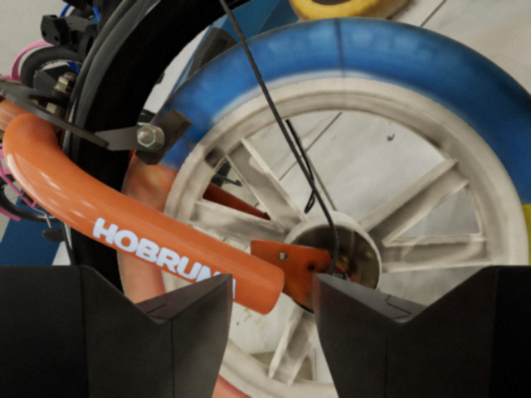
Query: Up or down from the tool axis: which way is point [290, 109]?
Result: Up.
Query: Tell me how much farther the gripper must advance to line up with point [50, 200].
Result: 1.0 inches.
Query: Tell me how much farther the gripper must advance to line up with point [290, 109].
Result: 2.9 inches.
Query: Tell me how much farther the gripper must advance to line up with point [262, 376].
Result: 3.4 inches.
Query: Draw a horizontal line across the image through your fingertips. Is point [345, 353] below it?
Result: Yes.
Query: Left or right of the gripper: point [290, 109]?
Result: Right.
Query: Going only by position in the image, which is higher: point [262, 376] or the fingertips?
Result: The fingertips.
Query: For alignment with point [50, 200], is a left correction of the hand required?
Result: Yes.
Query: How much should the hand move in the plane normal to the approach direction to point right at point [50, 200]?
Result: Left: 3.6 inches, then up: 1.1 inches.
